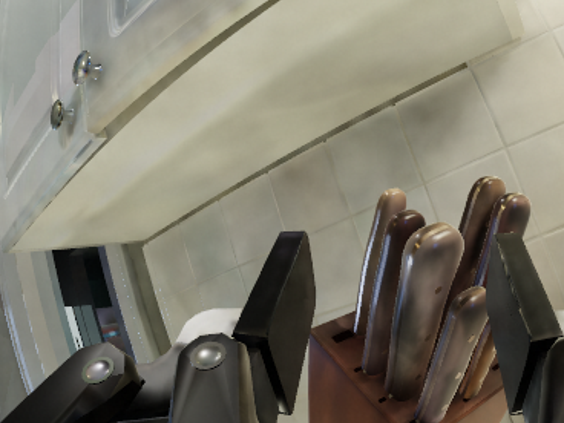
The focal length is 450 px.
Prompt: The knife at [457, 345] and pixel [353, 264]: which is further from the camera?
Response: Pixel [353, 264].

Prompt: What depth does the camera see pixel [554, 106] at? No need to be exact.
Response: 42 centimetres.

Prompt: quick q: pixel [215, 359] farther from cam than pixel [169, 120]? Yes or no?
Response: No.

